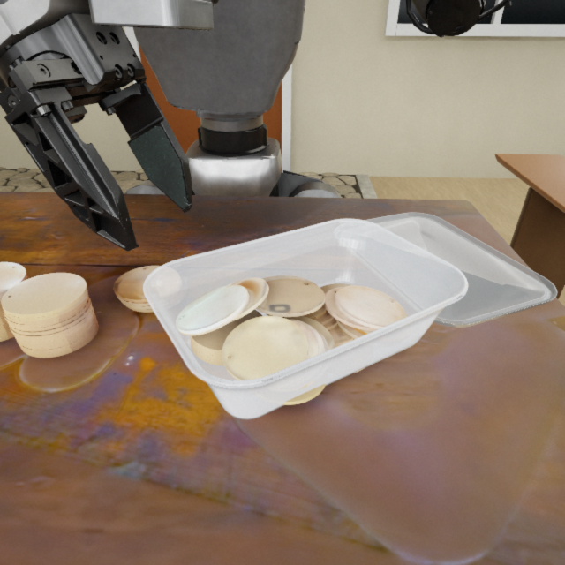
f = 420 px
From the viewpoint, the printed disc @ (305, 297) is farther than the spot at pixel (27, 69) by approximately 4 in.
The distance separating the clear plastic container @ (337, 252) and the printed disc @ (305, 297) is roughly 3 in.
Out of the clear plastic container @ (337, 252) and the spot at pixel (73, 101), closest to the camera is the spot at pixel (73, 101).
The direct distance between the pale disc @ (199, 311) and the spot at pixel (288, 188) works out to 15 in.
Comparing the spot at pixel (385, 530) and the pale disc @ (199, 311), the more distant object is the pale disc @ (199, 311).
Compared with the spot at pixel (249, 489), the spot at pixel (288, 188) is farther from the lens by 16 in.
